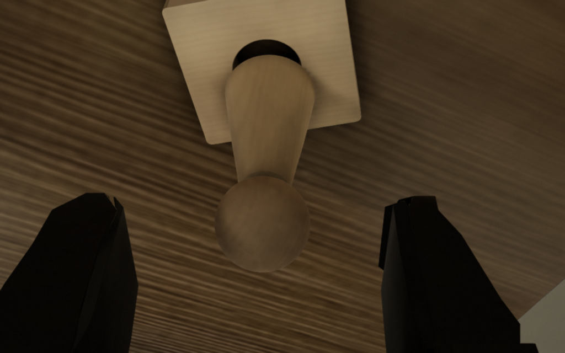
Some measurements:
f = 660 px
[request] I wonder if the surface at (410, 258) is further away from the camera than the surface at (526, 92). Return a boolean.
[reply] False
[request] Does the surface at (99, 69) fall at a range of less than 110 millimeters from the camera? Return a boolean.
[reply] False
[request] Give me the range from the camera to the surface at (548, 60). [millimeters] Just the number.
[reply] 183
